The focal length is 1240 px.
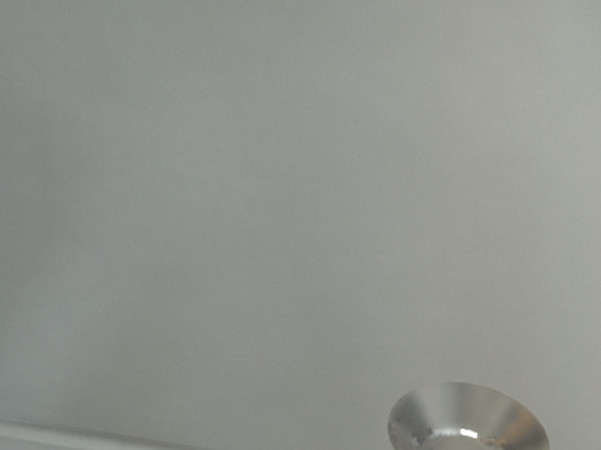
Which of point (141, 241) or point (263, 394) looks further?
point (263, 394)

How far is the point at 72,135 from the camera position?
1.019ft

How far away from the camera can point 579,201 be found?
282mm

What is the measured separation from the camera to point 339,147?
11.44 inches

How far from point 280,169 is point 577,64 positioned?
0.077 meters

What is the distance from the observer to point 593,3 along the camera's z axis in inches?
9.88

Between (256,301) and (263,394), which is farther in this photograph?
(263,394)

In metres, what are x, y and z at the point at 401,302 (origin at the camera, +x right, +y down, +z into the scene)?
(0.026, 0.020, 0.316)

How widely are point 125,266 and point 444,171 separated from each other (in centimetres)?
9.6

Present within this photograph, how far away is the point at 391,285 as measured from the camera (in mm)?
313

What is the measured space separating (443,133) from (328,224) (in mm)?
41

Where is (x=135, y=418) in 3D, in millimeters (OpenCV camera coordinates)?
(-49, 58, 374)

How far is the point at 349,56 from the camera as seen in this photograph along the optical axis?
0.274m

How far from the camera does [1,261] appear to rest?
13.64 inches

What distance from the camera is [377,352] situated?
329mm

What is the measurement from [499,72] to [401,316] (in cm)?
7.8
